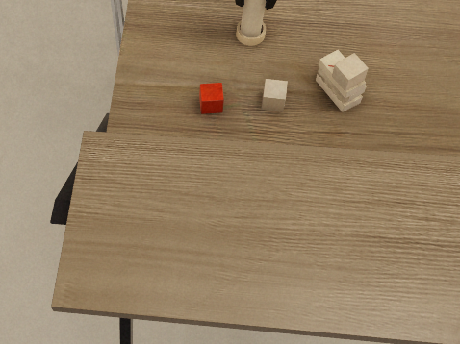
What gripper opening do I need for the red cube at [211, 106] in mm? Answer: 32 millimetres.
